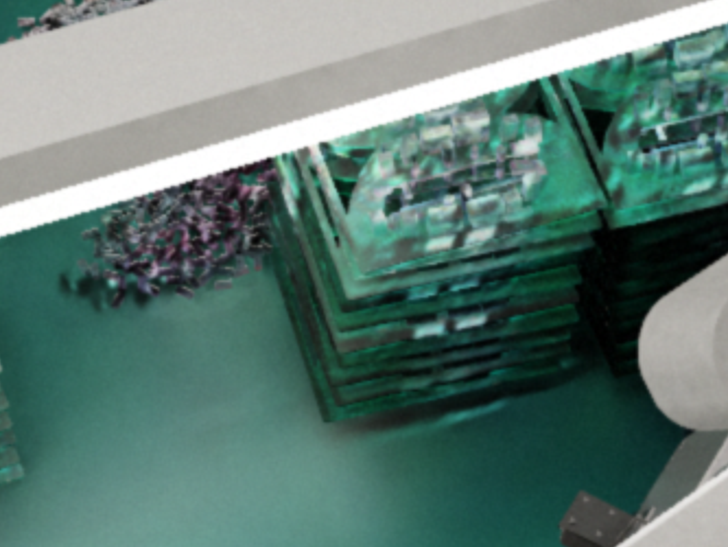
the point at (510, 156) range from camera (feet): 6.8
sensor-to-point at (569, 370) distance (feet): 7.2
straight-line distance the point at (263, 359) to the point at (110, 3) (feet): 1.1
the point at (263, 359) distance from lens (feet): 7.2
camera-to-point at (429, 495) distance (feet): 7.0
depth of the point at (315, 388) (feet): 7.1
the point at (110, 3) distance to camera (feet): 7.9
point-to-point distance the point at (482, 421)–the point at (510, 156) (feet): 0.6
